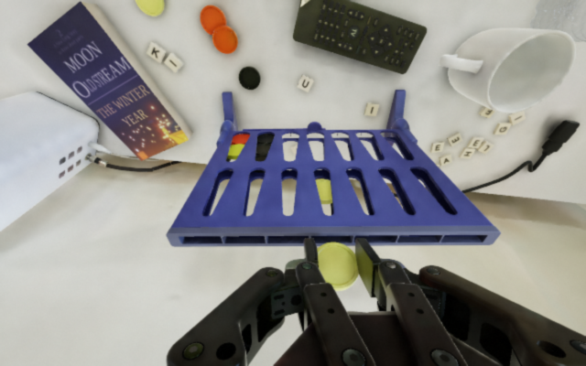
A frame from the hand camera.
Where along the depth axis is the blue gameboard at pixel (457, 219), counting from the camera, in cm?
Approx. 19 cm.

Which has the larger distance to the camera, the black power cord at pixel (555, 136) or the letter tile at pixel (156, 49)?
The black power cord.

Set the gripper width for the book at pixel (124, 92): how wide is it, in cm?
Approx. 10 cm.

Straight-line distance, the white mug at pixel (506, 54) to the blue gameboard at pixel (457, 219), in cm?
Approx. 19 cm.

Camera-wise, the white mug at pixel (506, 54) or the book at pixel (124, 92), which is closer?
The white mug.

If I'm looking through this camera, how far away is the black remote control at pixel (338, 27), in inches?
Approx. 11 in.

